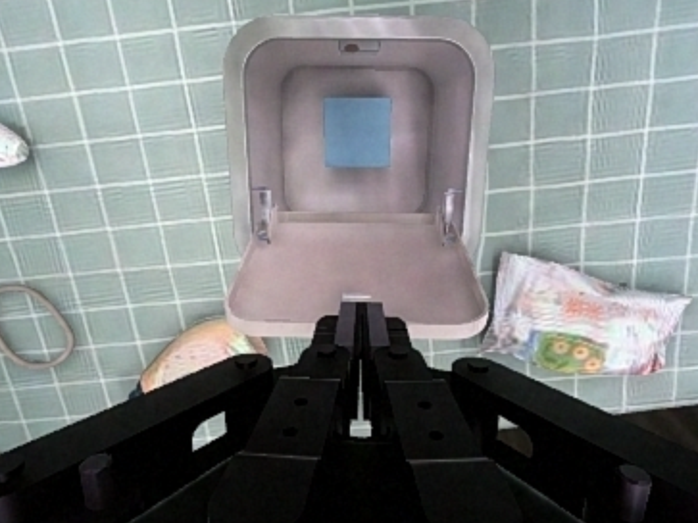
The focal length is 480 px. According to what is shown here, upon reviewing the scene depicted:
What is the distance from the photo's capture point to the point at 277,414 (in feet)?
0.267

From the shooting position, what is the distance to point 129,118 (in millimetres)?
419

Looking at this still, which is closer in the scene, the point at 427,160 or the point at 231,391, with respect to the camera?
the point at 231,391

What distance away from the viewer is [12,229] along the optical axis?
1.470ft

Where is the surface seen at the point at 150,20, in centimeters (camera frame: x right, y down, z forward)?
(-16.2, -19.7, 39.8)

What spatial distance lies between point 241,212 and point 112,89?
230 mm

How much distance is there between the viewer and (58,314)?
0.466 m

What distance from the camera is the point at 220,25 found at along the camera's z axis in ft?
1.308

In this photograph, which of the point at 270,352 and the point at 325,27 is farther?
the point at 270,352

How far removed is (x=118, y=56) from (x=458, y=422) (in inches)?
17.16

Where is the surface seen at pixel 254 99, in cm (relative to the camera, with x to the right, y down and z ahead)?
(-6.2, -10.7, 32.0)

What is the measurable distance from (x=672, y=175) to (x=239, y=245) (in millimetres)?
386

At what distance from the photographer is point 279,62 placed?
358 mm

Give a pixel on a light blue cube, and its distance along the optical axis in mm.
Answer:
(360,133), 368 mm

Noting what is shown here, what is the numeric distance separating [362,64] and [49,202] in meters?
0.308

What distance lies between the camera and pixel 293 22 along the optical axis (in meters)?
0.247

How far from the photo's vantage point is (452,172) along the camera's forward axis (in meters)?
0.340

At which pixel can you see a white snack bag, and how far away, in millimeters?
(612, 318), 422 millimeters

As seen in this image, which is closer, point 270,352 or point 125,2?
point 125,2
